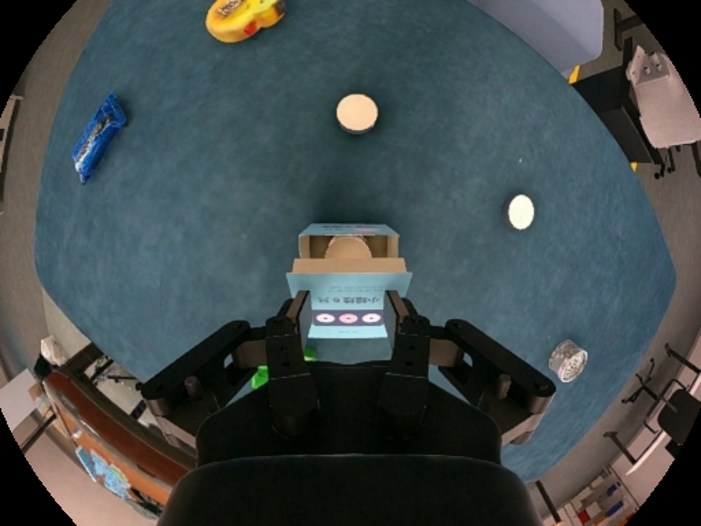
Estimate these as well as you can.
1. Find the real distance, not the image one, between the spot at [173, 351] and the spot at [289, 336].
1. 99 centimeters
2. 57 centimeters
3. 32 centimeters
3
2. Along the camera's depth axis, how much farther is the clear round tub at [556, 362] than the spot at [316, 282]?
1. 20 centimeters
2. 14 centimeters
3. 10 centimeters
2
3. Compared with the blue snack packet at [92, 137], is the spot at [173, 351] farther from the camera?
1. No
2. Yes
2
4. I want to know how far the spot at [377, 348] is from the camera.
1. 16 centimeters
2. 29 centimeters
2
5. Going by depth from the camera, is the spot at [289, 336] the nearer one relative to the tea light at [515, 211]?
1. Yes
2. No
1
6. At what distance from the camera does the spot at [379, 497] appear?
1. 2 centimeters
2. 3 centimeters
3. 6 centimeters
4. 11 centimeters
1
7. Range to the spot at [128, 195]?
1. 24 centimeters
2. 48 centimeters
1
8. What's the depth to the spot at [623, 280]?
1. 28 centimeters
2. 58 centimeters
1
